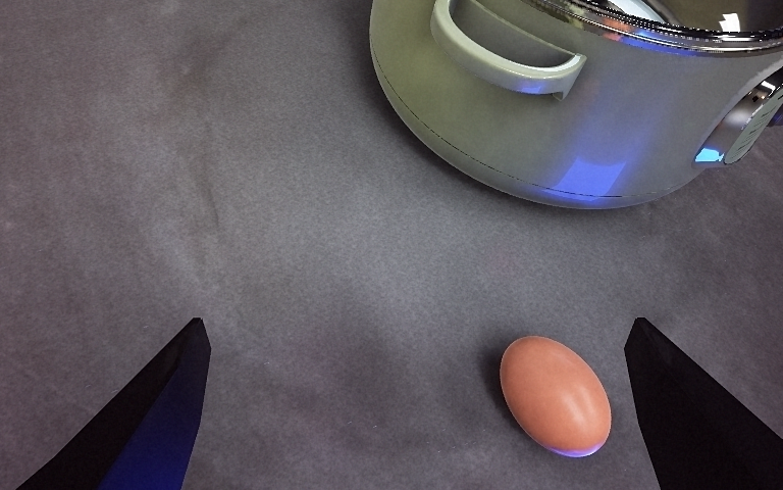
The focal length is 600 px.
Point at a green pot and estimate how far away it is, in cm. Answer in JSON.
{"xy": [511, 87], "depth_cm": 25.8}
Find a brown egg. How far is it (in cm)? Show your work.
Position in the image: (554, 387)
Edges: (523, 428), (587, 364)
Apparent span = √((587 - 523)² + (428 - 364)²) = 91 px
Physical span ≈ 4.2 cm
Depth = focal length × physical span / apparent span = 600 × 4.2 / 91 = 27.7 cm
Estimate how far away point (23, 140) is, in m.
0.341
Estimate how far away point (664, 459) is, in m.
0.114
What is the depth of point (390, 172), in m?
0.372
